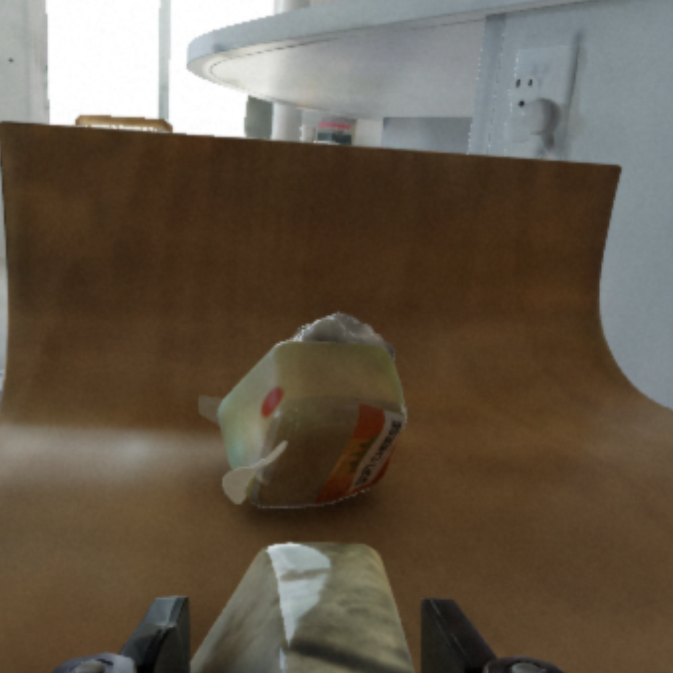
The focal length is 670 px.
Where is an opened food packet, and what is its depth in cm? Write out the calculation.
Position in the image: (330, 449)
Edge pixels: (224, 443), (400, 387)
Size in pixels = √((400 - 224)² + (443 - 387)²) = 185 px
Actual size ≈ 6.5 cm
Depth = focal length · actual size / size in pixels = 670 · 6.5 / 185 = 23.5 cm
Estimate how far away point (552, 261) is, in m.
0.410
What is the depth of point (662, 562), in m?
0.222
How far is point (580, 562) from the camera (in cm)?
22.0
